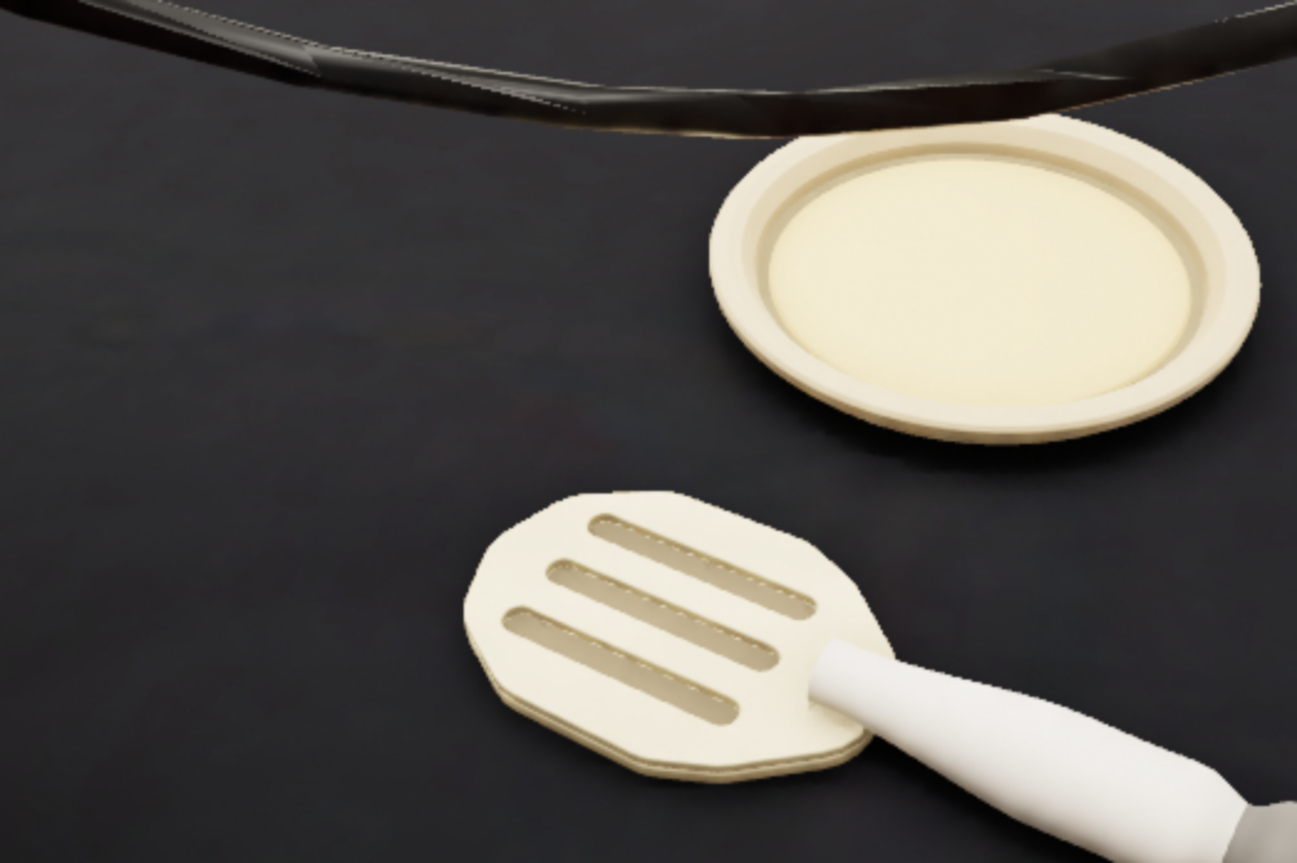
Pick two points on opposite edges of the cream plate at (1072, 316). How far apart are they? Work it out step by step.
Actual size ≈ 12.7 cm
Edge pixels: (721, 308), (1257, 259)
Apparent size = √((1257 − 721)² + (308 − 259)²) = 538 px
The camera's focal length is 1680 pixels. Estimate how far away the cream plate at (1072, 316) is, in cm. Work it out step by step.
Depth = focal length × actual size ÷ apparent size = 1680 × 12.7 ÷ 538 = 39.7 cm
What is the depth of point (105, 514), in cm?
35.9
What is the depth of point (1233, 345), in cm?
37.3
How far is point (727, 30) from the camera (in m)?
0.50
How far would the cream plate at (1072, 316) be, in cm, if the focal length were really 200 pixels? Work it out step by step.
Depth = focal length × actual size ÷ apparent size = 200 × 12.7 ÷ 538 = 4.7 cm
